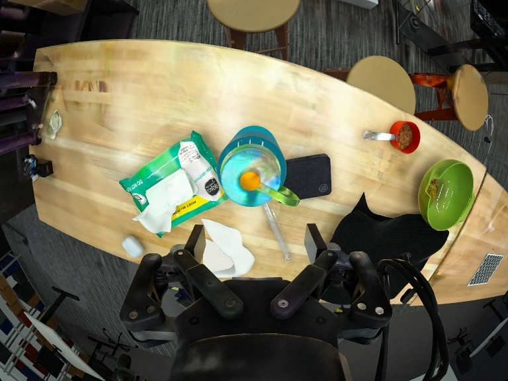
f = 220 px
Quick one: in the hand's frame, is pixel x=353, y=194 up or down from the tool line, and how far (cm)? Down by 8.3 cm.
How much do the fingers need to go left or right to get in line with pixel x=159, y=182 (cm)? Left by 19.3 cm.
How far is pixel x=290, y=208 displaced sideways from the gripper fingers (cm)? Right by 8.2 cm.
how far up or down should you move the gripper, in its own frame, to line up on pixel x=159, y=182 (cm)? Down by 3.6 cm.
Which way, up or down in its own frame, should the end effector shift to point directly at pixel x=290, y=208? Down.
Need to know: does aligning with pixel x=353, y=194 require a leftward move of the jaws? Nope.
